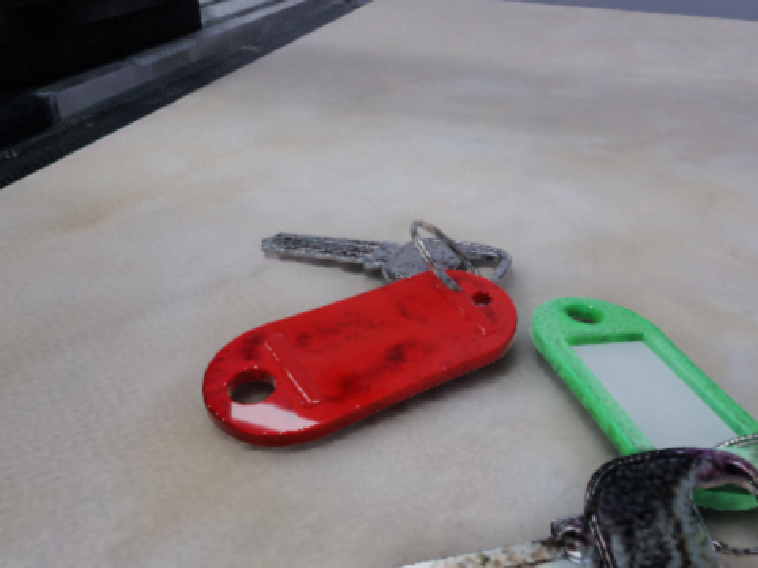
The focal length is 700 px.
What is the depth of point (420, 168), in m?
0.186
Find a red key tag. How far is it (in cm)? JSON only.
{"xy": [405, 336], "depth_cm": 10.5}
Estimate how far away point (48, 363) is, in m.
0.104
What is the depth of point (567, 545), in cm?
7.4
